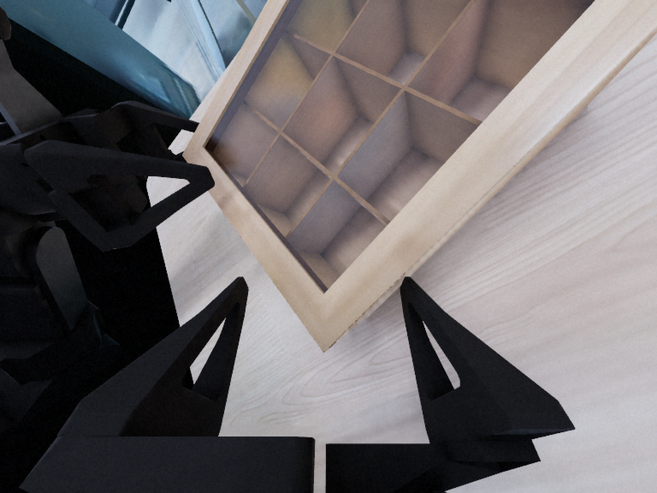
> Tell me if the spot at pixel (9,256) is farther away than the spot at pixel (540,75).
yes
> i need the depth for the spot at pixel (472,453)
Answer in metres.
0.072 meters
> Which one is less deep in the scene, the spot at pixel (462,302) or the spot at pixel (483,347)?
the spot at pixel (483,347)
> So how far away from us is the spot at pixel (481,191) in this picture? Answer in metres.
0.094 meters
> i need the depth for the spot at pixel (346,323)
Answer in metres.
0.115 meters
